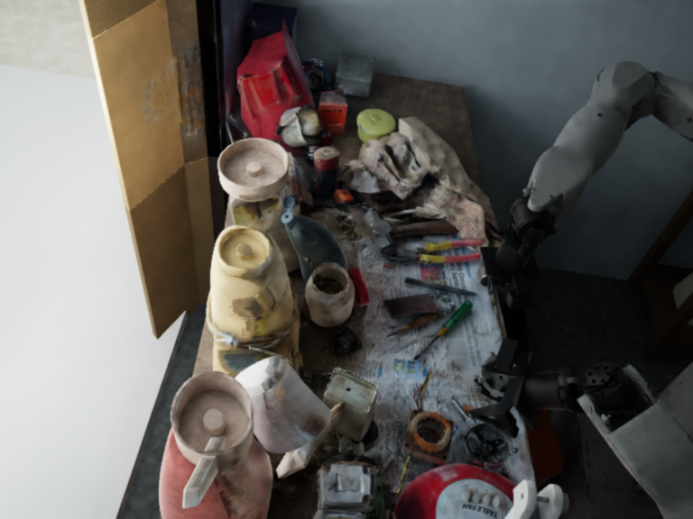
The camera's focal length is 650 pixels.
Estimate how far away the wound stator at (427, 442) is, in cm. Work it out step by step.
Physical size ≈ 8.2 cm
Opposite edges: (423, 460), (435, 411)
Size in pixels = √((435 − 423)² + (460 − 411)²) = 50 px
Depth = focal length × physical size ÷ size in pixels = 650 × 8.2 ÷ 50 = 106.6 cm
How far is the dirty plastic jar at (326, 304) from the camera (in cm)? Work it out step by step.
Physical size ≈ 12.3 cm
Opposite edges: (321, 326), (336, 264)
Size in pixels = √((336 − 321)² + (326 − 264)²) = 64 px
Depth = focal length × physical size ÷ size in pixels = 650 × 12.3 ÷ 64 = 124.9 cm
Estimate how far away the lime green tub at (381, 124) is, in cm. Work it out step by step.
Physical size ≈ 9.6 cm
Opposite edges: (358, 129), (393, 117)
Size in pixels = √((393 − 358)² + (129 − 117)²) = 37 px
Depth = focal length × physical size ÷ size in pixels = 650 × 9.6 ÷ 37 = 168.6 cm
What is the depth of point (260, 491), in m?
0.919
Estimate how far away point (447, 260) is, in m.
1.383
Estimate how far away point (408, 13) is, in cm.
170.7
